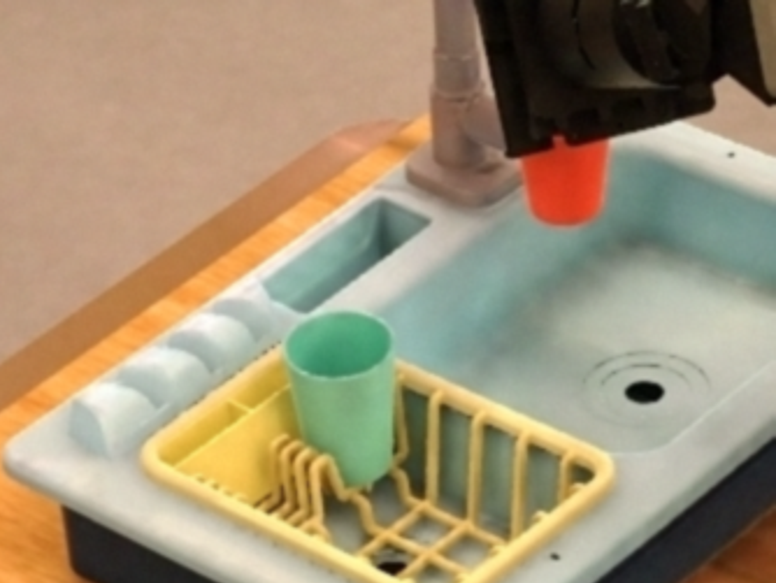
The real-world length of the green cup at [331, 370] comes to approximately 7 cm.
Looking through the camera, the yellow dish rack is about 226 cm away.
The green cup at [331, 370] has a depth from the camera of 228 cm.
The green cup at [331, 370] measures 4 cm across.
